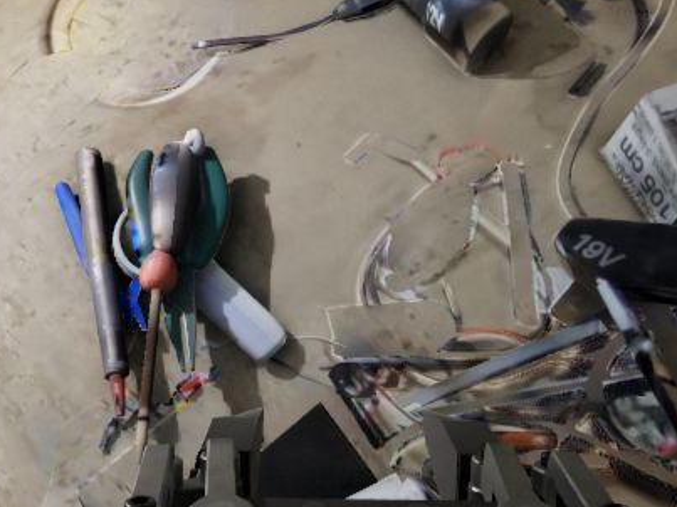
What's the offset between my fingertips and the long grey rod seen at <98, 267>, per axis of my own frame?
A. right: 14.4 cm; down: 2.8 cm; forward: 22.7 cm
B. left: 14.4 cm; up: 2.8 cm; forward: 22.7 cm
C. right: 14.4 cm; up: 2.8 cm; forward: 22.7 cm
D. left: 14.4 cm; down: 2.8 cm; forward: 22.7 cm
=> B
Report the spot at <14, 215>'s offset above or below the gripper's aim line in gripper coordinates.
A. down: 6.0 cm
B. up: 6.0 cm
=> B
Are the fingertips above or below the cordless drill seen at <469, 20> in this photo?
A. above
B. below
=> B
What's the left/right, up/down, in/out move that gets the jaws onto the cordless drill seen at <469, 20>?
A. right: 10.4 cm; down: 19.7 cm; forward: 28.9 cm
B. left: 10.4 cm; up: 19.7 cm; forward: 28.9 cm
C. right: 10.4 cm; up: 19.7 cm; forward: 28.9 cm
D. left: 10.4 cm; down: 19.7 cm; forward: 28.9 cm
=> C
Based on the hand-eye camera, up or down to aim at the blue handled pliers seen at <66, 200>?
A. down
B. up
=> B
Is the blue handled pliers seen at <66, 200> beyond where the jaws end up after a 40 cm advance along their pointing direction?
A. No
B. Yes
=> A
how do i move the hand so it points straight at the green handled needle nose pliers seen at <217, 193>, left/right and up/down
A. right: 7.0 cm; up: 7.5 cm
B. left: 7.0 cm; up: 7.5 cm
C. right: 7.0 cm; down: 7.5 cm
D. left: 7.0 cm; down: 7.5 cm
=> B
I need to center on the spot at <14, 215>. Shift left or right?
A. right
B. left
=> B
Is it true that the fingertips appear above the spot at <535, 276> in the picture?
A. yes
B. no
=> B
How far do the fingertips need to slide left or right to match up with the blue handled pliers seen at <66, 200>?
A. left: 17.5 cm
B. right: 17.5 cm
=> A
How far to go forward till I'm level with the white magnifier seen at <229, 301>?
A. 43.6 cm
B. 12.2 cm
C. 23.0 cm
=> C
